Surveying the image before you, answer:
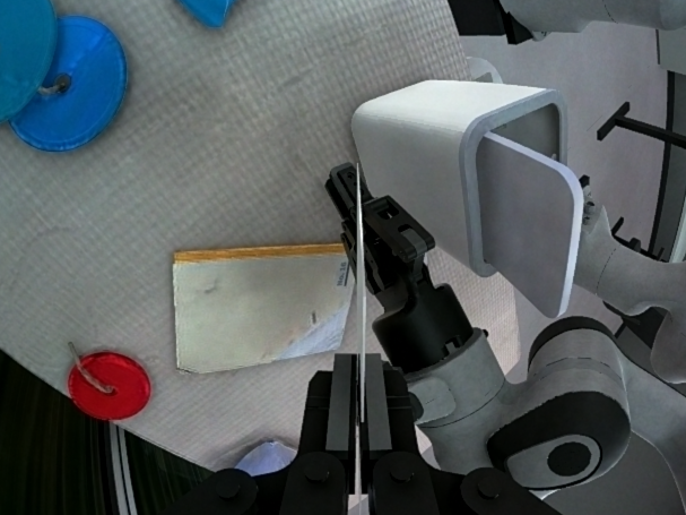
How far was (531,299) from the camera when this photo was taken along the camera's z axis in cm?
24.4

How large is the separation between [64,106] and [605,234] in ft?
2.58

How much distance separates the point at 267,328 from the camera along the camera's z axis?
0.40 m

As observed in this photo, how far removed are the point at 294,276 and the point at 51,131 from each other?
282mm

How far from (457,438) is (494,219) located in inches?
6.79

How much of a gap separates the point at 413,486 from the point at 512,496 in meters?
0.02

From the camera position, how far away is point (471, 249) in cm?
26.9

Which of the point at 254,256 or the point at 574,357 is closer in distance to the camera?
the point at 574,357

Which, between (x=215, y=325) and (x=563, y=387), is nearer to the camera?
(x=563, y=387)

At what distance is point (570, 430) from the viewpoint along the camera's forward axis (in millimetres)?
187

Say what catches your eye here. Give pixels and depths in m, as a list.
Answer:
- beige book (259, 323): 0.395 m
- white trash bin (512, 171): 0.209 m
- teal disc (18, 50): 0.162 m
- red disc (87, 396): 0.311 m

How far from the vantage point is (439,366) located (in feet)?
0.83

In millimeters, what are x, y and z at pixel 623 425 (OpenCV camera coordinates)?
(192, 113, 179)

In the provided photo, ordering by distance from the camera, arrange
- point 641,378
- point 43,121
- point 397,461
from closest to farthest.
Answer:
point 397,461
point 43,121
point 641,378

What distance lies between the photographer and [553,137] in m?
0.29

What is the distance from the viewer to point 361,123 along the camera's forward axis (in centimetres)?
33.2

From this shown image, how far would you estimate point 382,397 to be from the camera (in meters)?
0.09

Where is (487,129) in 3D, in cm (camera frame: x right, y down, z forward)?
(9.7, -8.8, 22.4)
